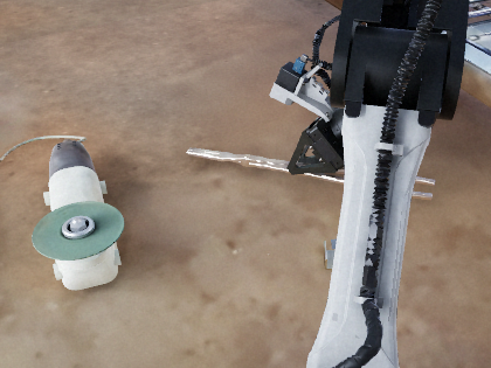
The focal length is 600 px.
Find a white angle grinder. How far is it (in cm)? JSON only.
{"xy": [88, 256], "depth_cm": 59.2}
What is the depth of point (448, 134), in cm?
95.9
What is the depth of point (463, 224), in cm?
78.2
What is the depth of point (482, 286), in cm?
69.4
